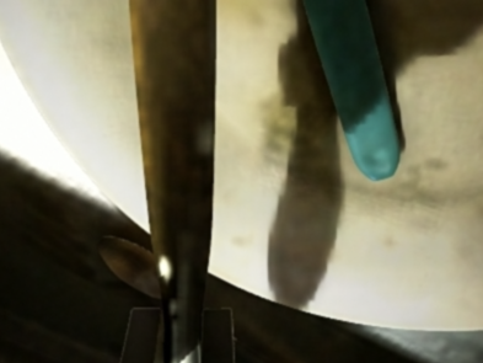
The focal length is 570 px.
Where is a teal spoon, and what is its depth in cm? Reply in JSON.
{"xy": [343, 19], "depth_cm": 16.0}
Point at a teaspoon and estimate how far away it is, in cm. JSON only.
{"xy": [139, 265], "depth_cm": 24.7}
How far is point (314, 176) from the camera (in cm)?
20.0
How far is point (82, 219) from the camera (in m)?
0.240
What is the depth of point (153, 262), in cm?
24.4
